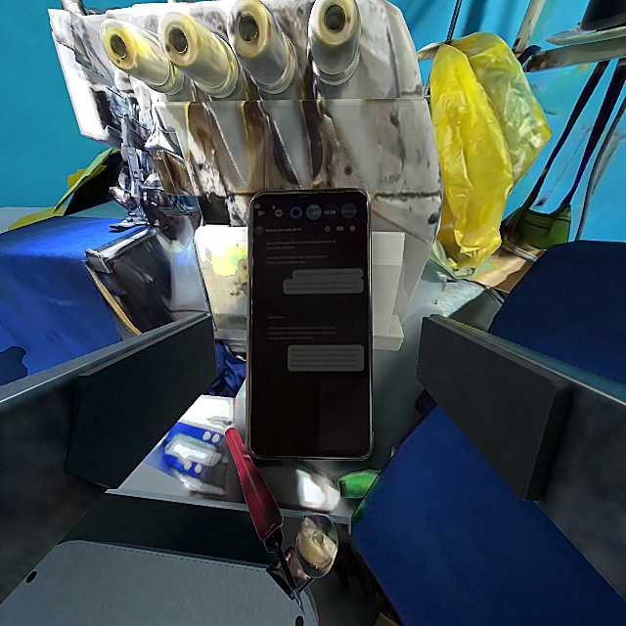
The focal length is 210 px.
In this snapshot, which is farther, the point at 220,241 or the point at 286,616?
the point at 286,616

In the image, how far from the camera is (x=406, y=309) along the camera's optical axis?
0.19 m

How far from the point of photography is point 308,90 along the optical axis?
115 mm

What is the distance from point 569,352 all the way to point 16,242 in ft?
1.09

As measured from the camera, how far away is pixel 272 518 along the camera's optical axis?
0.336 ft

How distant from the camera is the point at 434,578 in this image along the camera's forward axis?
8.0cm

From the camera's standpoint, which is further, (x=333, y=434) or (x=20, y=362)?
(x=20, y=362)

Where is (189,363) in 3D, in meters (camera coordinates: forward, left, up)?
(0.075, 0.043, -0.018)

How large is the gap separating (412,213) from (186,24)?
0.444 feet

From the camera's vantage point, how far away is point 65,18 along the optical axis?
11.0cm

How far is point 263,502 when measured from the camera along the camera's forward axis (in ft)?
0.35

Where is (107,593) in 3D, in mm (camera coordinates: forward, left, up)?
(329, 317, -431)

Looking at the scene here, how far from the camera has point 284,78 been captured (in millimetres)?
101

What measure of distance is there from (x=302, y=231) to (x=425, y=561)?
0.530 ft

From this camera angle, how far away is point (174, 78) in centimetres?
10.7

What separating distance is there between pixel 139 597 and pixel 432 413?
1.791 feet
